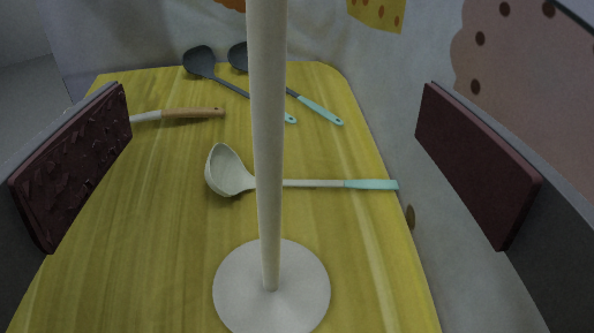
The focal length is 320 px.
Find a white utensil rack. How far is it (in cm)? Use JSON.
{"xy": [275, 297], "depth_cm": 34.7}
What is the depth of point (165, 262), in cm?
38.7
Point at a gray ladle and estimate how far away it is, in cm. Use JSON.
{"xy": [200, 66], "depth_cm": 70.6}
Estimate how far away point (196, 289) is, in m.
0.36
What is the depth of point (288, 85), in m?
0.67
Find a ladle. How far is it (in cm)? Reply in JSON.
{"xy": [233, 178], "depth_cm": 48.2}
